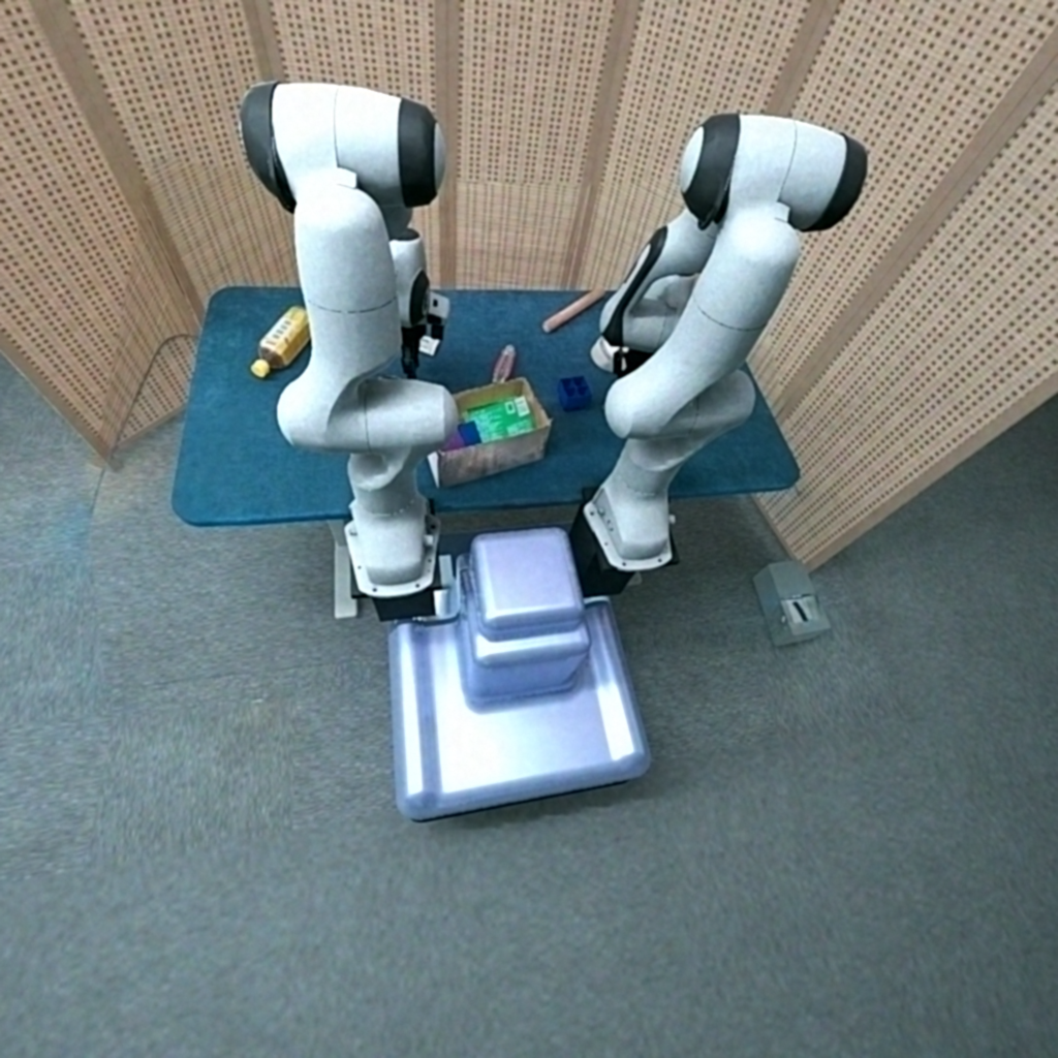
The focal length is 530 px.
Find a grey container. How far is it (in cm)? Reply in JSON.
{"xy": [791, 615], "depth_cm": 181.4}
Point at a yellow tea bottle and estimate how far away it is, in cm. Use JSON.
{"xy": [293, 323], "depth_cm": 125.3}
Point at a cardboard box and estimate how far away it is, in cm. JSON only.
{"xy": [465, 465], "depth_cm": 111.3}
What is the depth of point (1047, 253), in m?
1.11
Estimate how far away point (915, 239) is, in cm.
132.8
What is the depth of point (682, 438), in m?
0.91
